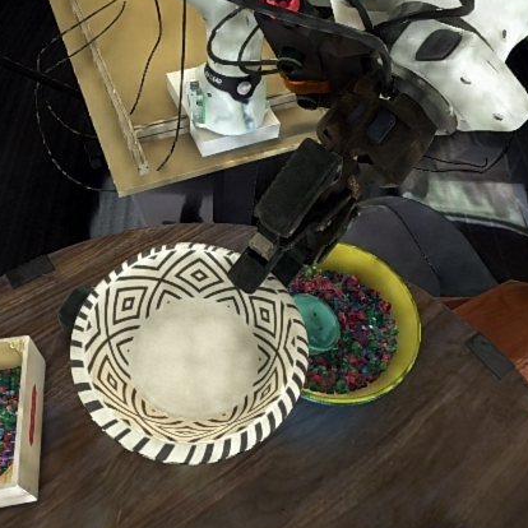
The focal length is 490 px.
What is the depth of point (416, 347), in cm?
46.3
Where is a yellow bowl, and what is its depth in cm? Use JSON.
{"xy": [407, 344], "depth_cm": 47.8}
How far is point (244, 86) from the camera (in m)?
1.01
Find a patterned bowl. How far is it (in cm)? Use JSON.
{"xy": [209, 343], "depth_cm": 35.2}
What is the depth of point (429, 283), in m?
1.41
